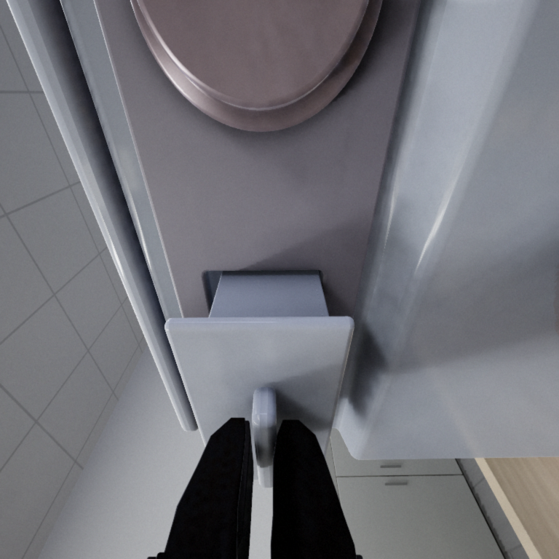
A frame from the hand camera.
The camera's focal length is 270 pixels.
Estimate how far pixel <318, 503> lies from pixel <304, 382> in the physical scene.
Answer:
about 2.8 cm
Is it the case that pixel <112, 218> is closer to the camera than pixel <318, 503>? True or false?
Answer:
false
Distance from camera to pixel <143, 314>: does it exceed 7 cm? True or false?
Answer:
true
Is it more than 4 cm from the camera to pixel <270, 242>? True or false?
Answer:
true
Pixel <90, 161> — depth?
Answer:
about 7.4 cm
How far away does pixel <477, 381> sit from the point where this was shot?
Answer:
about 10.8 cm
